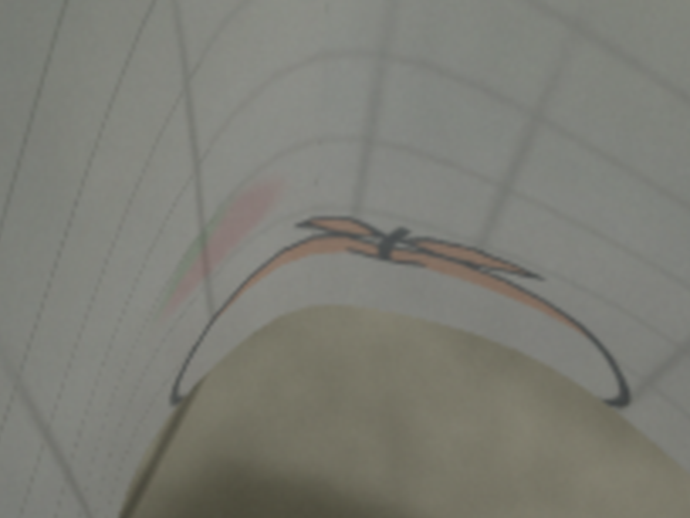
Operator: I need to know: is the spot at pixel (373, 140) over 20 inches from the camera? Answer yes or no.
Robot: Yes
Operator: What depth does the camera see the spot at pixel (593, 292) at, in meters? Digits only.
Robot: 0.697
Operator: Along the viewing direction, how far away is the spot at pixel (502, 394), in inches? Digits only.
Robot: 37.1
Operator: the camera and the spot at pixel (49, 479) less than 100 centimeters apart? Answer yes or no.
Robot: Yes
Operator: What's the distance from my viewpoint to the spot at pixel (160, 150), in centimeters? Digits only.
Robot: 50.0
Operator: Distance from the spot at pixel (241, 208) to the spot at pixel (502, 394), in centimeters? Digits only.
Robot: 31.4
